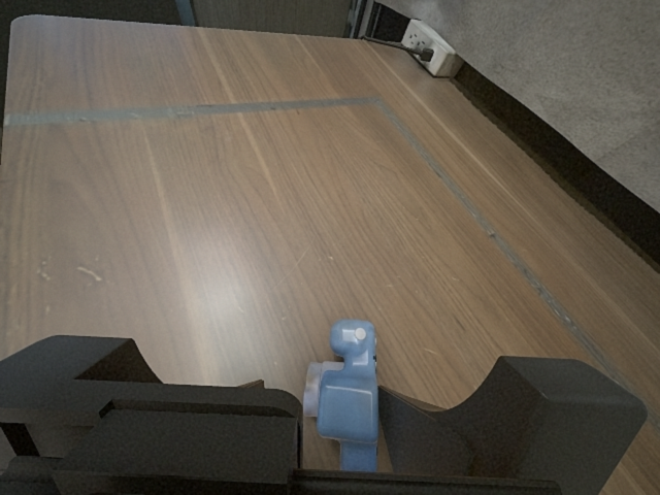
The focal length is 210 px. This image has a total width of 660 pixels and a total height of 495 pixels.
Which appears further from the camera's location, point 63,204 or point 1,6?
point 1,6

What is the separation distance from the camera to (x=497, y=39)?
380 millimetres

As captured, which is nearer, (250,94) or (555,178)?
(250,94)

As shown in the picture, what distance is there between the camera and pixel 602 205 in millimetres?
383

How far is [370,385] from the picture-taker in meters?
0.12

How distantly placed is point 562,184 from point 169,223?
61.6cm

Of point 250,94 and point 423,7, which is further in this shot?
point 423,7

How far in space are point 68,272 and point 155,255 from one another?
0.06m

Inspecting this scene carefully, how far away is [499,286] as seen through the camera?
251mm

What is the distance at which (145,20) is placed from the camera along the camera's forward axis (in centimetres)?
101.4

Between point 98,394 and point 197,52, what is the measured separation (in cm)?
47.1

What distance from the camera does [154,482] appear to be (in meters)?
0.03

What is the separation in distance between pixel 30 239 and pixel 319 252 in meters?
0.23

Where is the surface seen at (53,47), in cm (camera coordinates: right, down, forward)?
(-34.7, -25.0, 26.7)

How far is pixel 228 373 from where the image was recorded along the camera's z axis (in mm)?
157

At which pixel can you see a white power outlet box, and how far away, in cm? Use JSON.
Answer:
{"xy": [418, 46], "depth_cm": 48.5}

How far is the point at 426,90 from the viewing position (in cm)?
44.5

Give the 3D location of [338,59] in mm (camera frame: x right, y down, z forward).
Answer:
(17, -372, 421)
